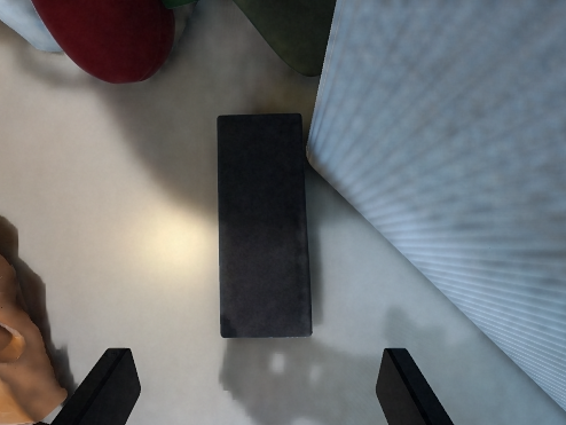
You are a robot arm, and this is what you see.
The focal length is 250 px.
**you're the gripper. is the spot at <293, 349> less than 1.8 inches from your fingertips?
[a] Yes
[b] No**
b

**Find the left/right offset of the spot at <485, 377> relative to the tips of the gripper.
[a] right 5.5 inches
[b] left 5.5 inches**
a

**How far off is the dark gray block at pixel <265, 171> from the fingertips in each gripper direction?
[a] right 0.1 inches, then up 2.2 inches, then forward 2.6 inches
[b] right 0.1 inches, then down 2.2 inches, then forward 2.6 inches**
a

**How far must the end effector move forward until its tips are level with the spot at <485, 377>?
[a] 1.5 inches
[b] 1.0 inches**
a

